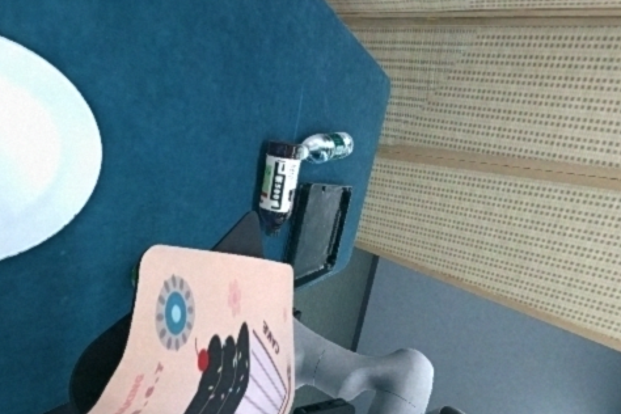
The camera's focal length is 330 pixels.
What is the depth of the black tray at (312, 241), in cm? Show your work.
Physical size ≈ 28.4 cm
Edges: (305, 285), (326, 183)
Size in pixels = √((326 - 305)² + (285 - 183)²) = 104 px
Depth = focal length × physical size / size in pixels = 330 × 28.4 / 104 = 90.1 cm
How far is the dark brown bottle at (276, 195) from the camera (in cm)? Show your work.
Physical size ≈ 17.5 cm
Edges: (272, 228), (285, 142)
Size in pixels = √((285 - 272)² + (228 - 142)²) = 87 px
Depth = focal length × physical size / size in pixels = 330 × 17.5 / 87 = 66.4 cm
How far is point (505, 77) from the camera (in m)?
1.134
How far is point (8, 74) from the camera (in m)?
0.298
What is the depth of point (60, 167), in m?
0.354
